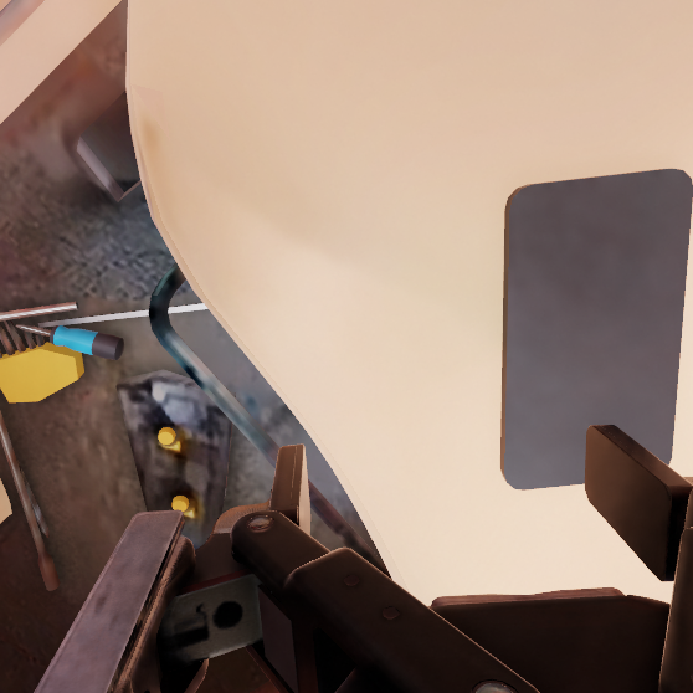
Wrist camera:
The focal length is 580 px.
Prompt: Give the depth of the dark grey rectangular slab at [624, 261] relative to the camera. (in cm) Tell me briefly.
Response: That's 21.5 centimetres.

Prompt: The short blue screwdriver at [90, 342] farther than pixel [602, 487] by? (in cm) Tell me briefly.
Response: About 31.5 centimetres further away.

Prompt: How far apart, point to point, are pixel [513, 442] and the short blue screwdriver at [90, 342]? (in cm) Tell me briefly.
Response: ~36.6 centimetres

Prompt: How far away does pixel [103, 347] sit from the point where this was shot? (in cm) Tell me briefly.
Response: The depth is 46.7 centimetres.

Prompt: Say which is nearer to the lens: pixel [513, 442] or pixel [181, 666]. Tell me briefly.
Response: The nearer one is pixel [181, 666].

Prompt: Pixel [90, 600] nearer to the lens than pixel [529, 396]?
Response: Yes

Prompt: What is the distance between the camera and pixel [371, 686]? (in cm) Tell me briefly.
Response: It's about 7.7 centimetres away.

